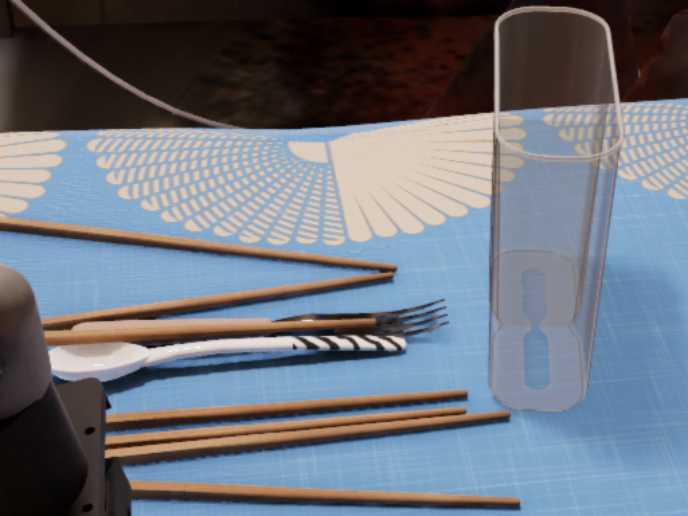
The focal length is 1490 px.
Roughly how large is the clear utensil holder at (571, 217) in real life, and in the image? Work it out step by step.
Physical size ≈ 20.4 cm
Edges: (551, 410), (561, 6)
Apparent size = √((561 − 551)² + (410 − 6)²) = 404 px
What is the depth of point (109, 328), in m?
0.734
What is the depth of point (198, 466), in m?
0.685
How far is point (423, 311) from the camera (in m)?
0.786
